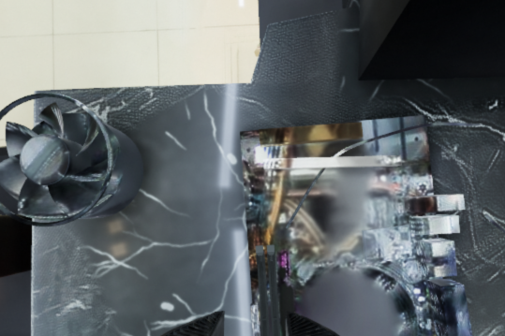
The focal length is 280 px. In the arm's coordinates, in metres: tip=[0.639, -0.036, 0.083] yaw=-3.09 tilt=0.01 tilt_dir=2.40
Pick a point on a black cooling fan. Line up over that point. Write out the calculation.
Black cooling fan: pixel (62, 170)
Going straight down, the gripper lands at: (267, 288)
Gap right in the picture ≈ -0.149 m
Gap up in the picture ≈ 0.099 m
Picture right, in the arm's axes = (cos(yaw), sin(yaw)) = (cos(-3.09), sin(-3.09)) = (-0.999, -0.052)
Picture up, in the arm's axes = (-sin(yaw), cos(yaw)) = (0.052, -0.999)
Move = gap right × picture right + gap up × picture up = -0.149 × (-0.999, -0.052) + 0.099 × (0.052, -0.999) = (0.154, -0.091) m
Goal = tip + move = (0.639, -0.036) + (0.154, -0.091) = (0.793, -0.127) m
Distance to move = √(0.154² + (-0.091)²) = 0.179 m
Lined up to begin with (within 0.02 m)? 0.179 ≥ 0.02, so no
